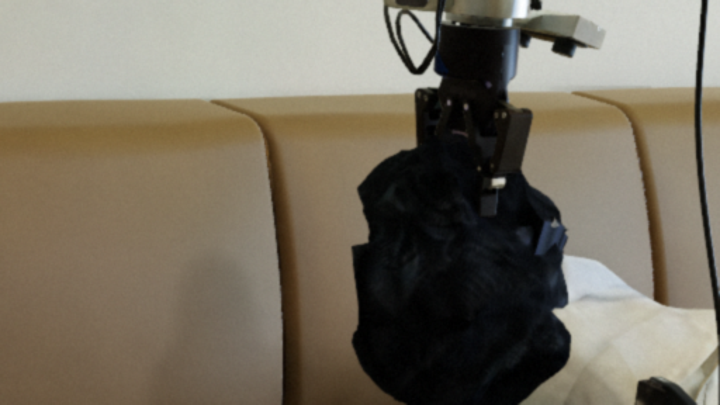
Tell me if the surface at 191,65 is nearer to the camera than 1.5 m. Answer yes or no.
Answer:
no
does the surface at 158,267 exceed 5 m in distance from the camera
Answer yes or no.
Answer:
no
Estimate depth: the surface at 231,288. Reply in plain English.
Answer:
The depth of the surface at 231,288 is 2.17 m.
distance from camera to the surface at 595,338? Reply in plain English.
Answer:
Relative to the camera, the surface at 595,338 sits at a depth of 2.30 m.
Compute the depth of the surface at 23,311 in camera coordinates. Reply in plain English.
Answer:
Relative to the camera, the surface at 23,311 sits at a depth of 2.00 m.
